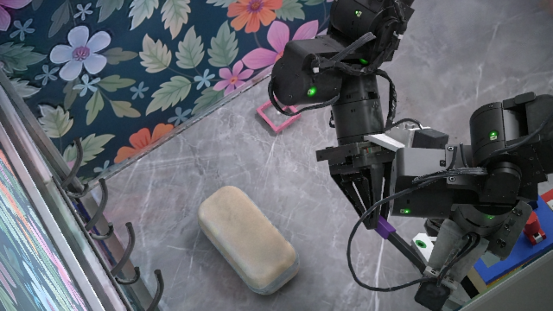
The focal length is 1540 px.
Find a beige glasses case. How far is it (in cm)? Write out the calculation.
Location: (261, 258)
Endpoints: (225, 258), (270, 221)
Size in pixels = sqrt((270 - 225)^2 + (258 - 221)^2) = 58 px
Actual size: about 7.6 cm
Distance from the camera = focal length * actual size / size in pixels = 1540 * 7.6 / 58 = 201.8 cm
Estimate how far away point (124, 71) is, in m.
2.188
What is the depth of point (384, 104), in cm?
211.2
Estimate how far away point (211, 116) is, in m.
2.209
